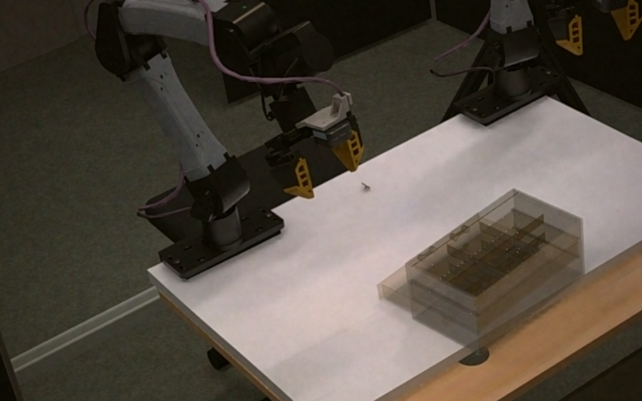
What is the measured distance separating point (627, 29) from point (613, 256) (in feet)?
1.124

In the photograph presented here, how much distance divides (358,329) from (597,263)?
37.5 cm

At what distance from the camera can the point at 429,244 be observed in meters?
2.135

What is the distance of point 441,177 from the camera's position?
2287mm

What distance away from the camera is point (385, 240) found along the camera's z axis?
2.159 m

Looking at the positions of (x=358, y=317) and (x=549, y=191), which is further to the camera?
(x=549, y=191)

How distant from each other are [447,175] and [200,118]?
454 millimetres

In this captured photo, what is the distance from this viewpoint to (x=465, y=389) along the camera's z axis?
6.152 ft

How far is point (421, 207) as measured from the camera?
7.285ft

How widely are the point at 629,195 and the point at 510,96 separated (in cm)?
34.0

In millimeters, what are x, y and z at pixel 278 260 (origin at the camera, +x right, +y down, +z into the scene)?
(-67, 96, 2152)

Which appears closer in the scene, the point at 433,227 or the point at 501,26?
the point at 433,227

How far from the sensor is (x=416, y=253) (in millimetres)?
2119

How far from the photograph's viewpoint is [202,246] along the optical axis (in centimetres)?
217.8

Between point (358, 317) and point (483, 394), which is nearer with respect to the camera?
point (483, 394)

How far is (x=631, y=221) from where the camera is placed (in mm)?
2109

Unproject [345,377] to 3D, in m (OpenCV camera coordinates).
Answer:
(0.035, 0.247, 1.898)
